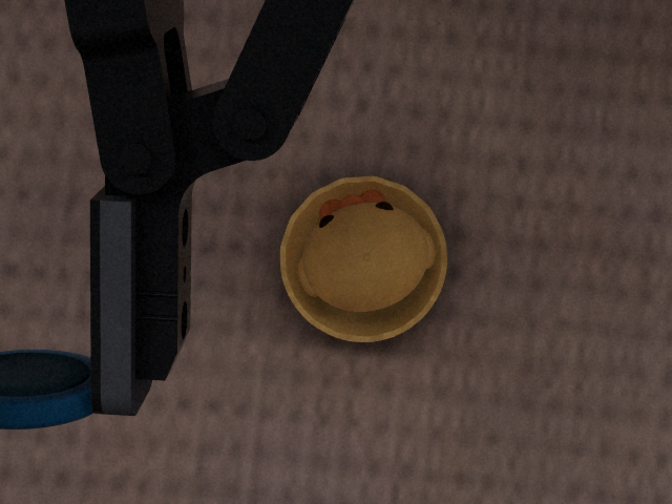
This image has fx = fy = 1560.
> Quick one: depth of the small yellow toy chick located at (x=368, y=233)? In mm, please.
417
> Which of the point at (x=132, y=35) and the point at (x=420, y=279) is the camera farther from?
point at (x=420, y=279)
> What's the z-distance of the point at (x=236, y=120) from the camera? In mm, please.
241
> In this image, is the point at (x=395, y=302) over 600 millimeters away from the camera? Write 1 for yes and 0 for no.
0
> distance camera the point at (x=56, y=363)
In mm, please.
272
